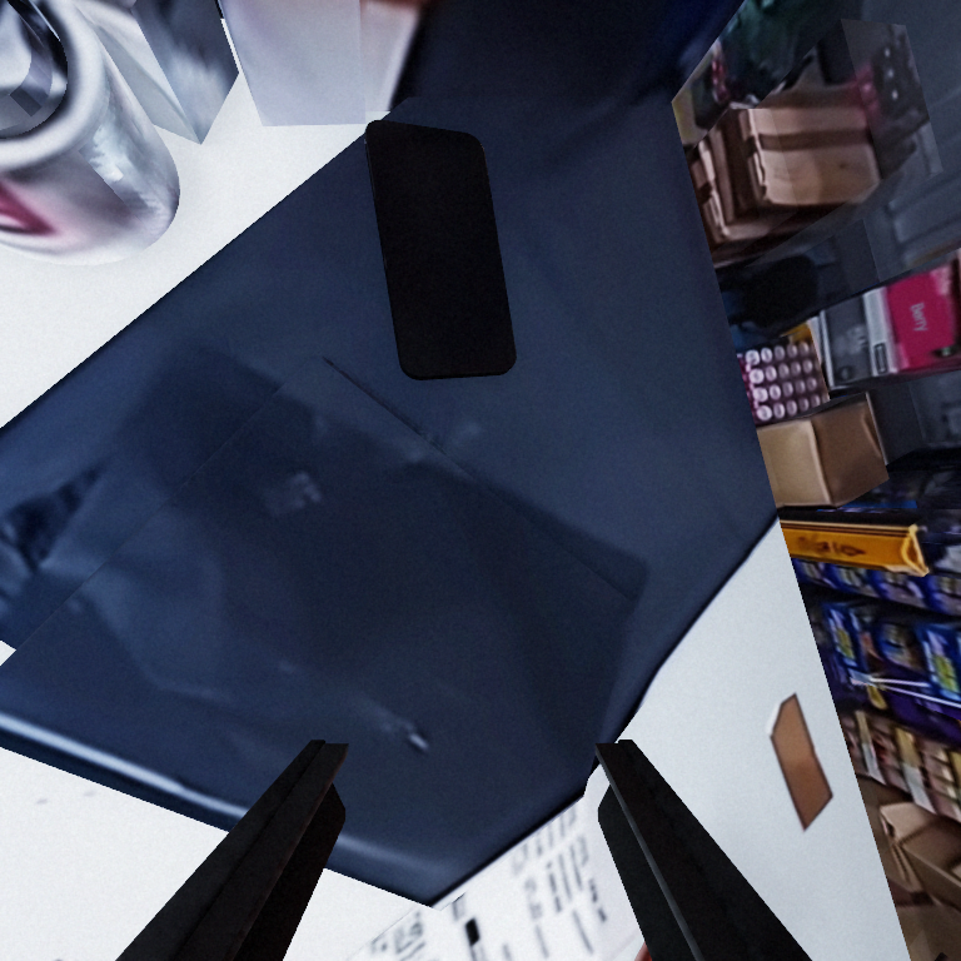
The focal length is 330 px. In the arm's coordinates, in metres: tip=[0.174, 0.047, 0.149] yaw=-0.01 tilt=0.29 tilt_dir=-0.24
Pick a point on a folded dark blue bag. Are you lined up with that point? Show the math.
Folded dark blue bag: pixel (147, 675)
Going straight down, the gripper lands at: (435, 641)
Gap right in the image ~ -0.141 m
Gap up in the image ~ 0.002 m
Image right, in the arm's axes = (cos(yaw), sin(yaw)) = (cos(-0.01), sin(-0.01)) = (1.000, -0.010)
Image up, in the arm's axes = (-sin(yaw), cos(yaw)) = (0.010, 1.000)
Move = gap right * image right + gap up * image up = -0.141 * (1.000, -0.010) + 0.002 * (0.010, 1.000) = (-0.141, 0.003) m
Target = tip + move = (0.174, 0.047) + (-0.141, 0.003) = (0.033, 0.050) m
Distance to move = sqrt((-0.141)**2 + 0.003**2) = 0.141 m
Lined up (within 0.02 m)? 0.141 >= 0.02, so no
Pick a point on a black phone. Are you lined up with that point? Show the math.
Black phone: pixel (431, 199)
Going straight down, the gripper lands at: (435, 641)
Gap right in the image ~ -0.006 m
Gap up in the image ~ 0.276 m
Image right, in the arm's axes = (cos(yaw), sin(yaw)) = (cos(-0.01), sin(-0.01)) = (1.000, -0.010)
Image up, in the arm's axes = (-sin(yaw), cos(yaw)) = (0.010, 1.000)
Move = gap right * image right + gap up * image up = -0.006 * (1.000, -0.010) + 0.276 * (0.010, 1.000) = (-0.003, 0.276) m
Target = tip + move = (0.174, 0.047) + (-0.003, 0.276) = (0.171, 0.323) m
Distance to move = sqrt((-0.003)**2 + 0.276**2) = 0.276 m
Lined up (within 0.02 m)? 0.276 >= 0.02, so no
